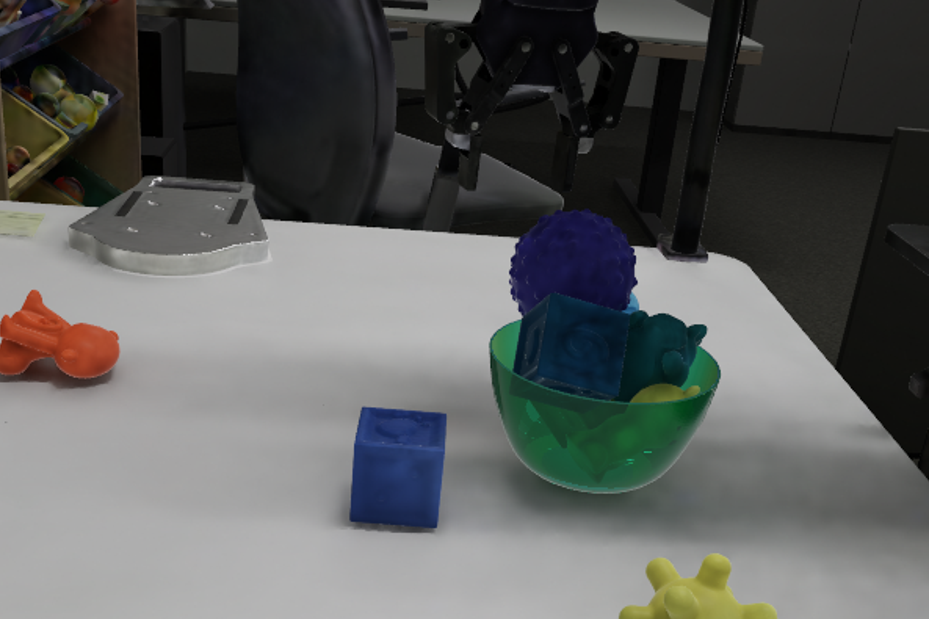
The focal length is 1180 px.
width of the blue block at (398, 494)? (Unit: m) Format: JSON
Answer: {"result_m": 0.05}
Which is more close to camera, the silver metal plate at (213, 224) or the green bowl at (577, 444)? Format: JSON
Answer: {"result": "green bowl"}
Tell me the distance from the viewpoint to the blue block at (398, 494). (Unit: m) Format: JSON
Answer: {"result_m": 0.70}
